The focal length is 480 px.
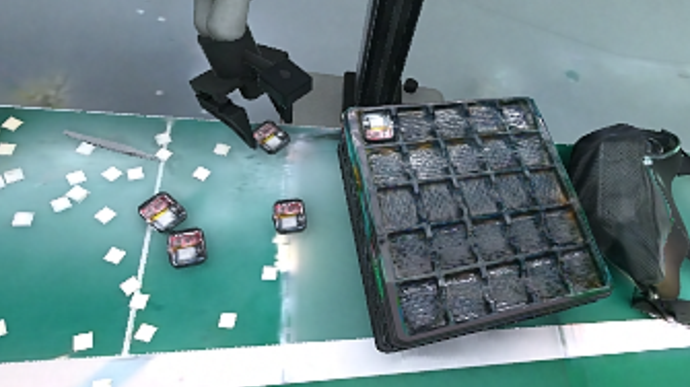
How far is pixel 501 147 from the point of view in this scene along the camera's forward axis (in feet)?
1.959

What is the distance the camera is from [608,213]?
60.8cm

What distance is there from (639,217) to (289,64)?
1.605ft

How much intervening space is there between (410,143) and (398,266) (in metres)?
0.156

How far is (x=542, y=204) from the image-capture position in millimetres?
551

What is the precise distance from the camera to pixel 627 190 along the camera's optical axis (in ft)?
1.996

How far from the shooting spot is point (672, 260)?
587 mm

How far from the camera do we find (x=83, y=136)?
0.668 m

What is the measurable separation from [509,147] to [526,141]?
0.031 m

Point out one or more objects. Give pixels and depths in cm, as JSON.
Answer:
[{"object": "dark grey bag", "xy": [643, 159], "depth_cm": 61.1}, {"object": "black pocket tray", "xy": [503, 215], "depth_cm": 53.9}, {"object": "black watch case", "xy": [169, 213], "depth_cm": 62.9}]

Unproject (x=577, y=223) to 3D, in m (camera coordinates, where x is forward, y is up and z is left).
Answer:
(0.549, -0.037, -0.290)

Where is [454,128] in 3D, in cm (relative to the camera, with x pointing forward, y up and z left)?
(60.6, 8.5, -14.6)

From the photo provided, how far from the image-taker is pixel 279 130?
2.274 feet

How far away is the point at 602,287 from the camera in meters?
0.508

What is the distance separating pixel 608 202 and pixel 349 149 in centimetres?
36.5
